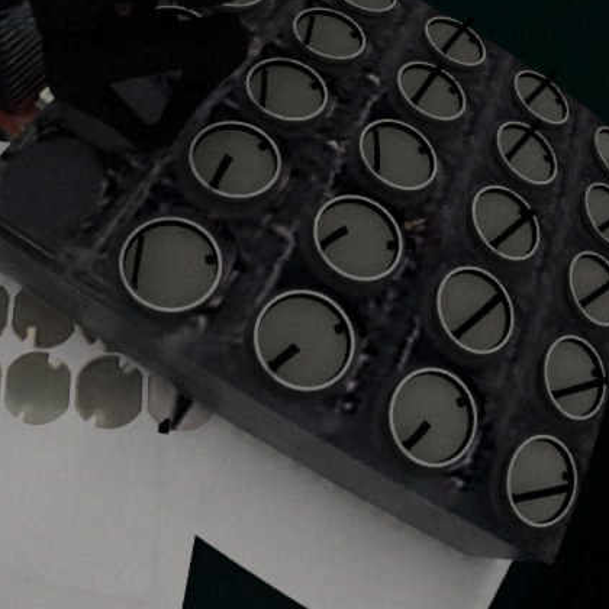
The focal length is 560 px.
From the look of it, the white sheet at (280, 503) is 30.4 centimeters from the camera.
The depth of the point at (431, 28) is 35.8 centimeters.
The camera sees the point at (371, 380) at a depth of 26.2 centimeters.
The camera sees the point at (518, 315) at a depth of 29.8 centimeters.
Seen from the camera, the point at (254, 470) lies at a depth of 30.7 centimeters.
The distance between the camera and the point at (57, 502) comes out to 27.1 centimeters.
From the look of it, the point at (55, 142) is 26.4 centimeters from the camera.
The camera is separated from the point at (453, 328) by 28.0 centimeters.
